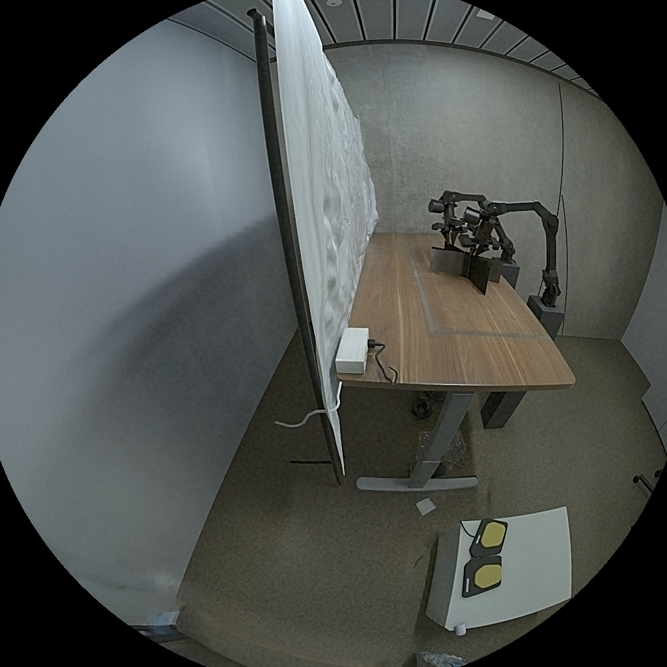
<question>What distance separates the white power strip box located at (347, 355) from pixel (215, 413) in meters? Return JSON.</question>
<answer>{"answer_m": 0.949}</answer>
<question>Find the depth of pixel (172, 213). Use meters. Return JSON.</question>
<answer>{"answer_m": 0.793}</answer>
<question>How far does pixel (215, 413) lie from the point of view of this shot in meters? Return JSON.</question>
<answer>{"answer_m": 1.166}</answer>
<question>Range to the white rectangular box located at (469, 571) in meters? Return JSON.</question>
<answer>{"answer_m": 0.472}</answer>
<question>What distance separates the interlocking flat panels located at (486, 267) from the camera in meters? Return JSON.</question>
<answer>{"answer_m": 0.818}</answer>
